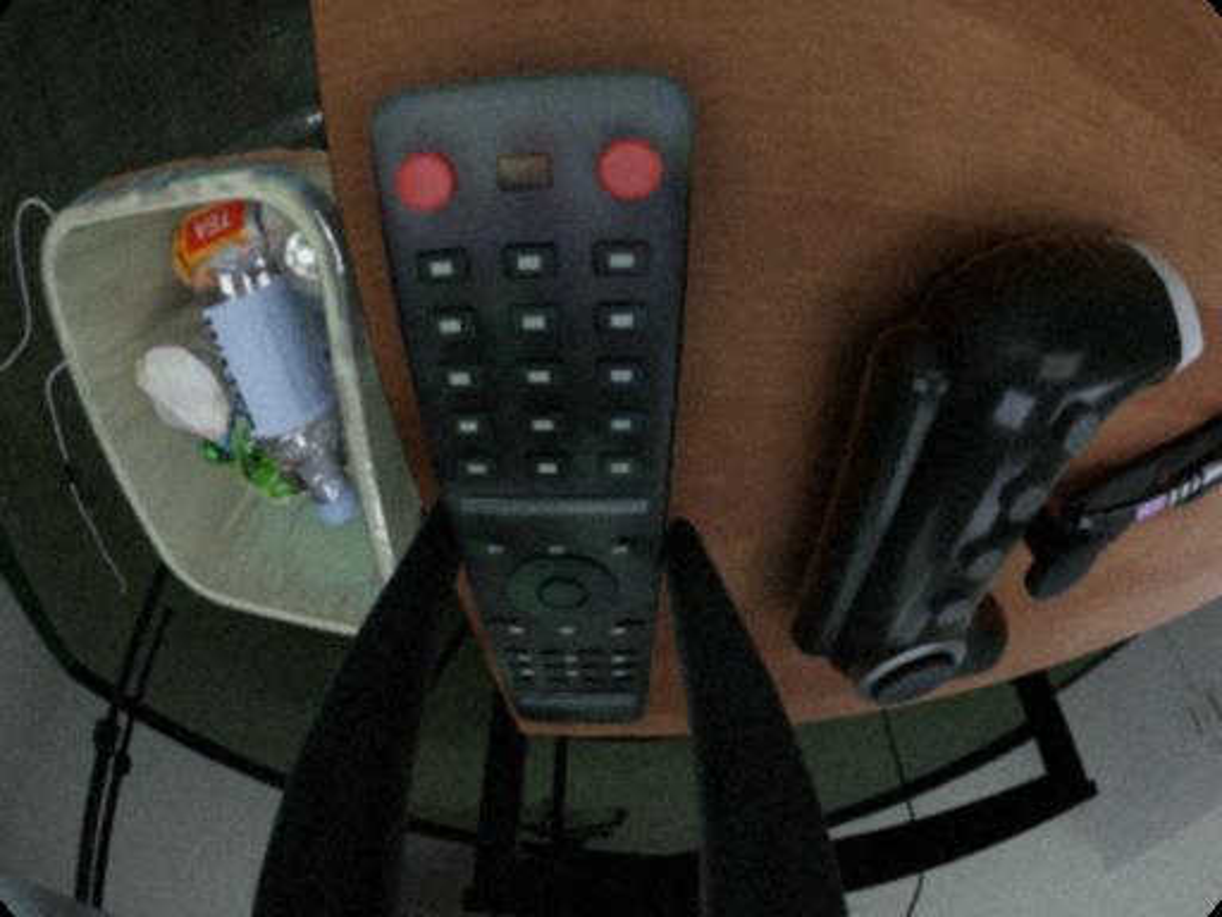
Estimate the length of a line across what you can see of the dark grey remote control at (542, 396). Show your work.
Real span ~ 4.3 cm
Endpoints: (415, 396), (677, 396)
Apparent span = 677 - 415 = 262 px
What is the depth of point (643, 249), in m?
0.065
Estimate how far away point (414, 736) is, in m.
0.075
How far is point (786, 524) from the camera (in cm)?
13.4
